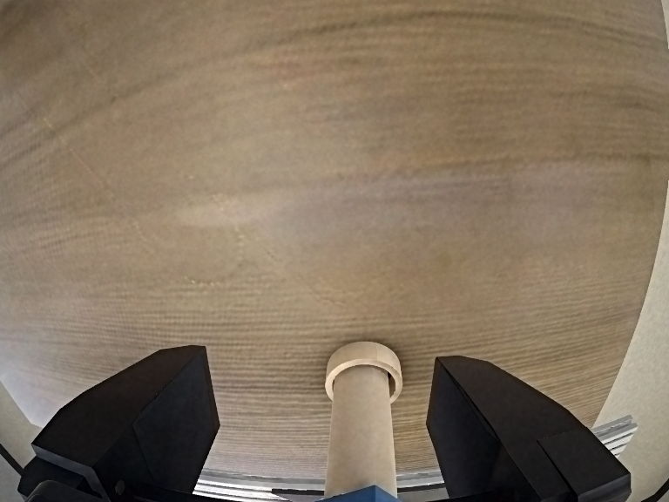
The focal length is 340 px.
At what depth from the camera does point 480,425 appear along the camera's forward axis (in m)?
0.047

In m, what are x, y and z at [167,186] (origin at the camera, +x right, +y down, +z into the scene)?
(-0.083, -0.032, 0.156)

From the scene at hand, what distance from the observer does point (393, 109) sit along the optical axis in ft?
0.450

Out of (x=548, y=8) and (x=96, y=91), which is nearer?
(x=548, y=8)

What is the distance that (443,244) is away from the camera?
160 mm

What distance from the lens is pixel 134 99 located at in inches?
5.47

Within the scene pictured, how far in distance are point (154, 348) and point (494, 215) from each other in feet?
0.711

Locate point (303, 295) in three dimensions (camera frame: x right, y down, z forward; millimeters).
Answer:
(-16, 23, 176)

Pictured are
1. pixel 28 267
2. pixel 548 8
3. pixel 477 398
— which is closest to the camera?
pixel 477 398

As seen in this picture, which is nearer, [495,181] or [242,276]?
[495,181]

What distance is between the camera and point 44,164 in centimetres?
15.3

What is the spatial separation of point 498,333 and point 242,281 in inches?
5.75

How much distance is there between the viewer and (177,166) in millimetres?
152

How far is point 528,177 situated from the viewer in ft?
0.472

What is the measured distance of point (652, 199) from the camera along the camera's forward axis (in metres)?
0.140

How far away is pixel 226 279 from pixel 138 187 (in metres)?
0.068

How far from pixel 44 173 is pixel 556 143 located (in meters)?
0.286
